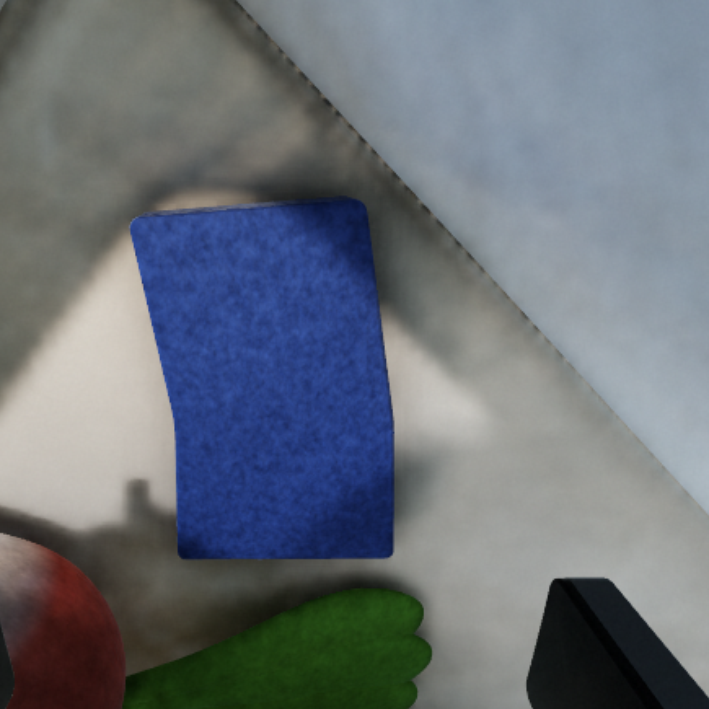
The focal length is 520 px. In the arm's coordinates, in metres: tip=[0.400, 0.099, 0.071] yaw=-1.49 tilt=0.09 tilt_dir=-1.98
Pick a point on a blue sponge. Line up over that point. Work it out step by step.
Blue sponge: at (310, 315)
Spot straight below the gripper: (254, 427)
Gap right in the image ≈ 0.013 m
Gap up in the image ≈ 0.028 m
Image right, in the arm's axes = (cos(yaw), sin(yaw)) = (cos(-1.49), sin(-1.49)) = (0.081, -0.997)
Image up, in the arm's axes = (-sin(yaw), cos(yaw)) = (0.997, 0.081)
Move = gap right * image right + gap up * image up = 0.013 * (0.081, -0.997) + 0.028 * (0.997, 0.081) = (0.029, -0.011) m
Target = tip + move = (0.400, 0.099) + (0.029, -0.011) = (0.429, 0.088) m
Length of the move = sqrt(0.029^2 + (-0.011)^2) = 0.031 m
Already lined up (within 0.02 m)? 0.031 >= 0.02, so no
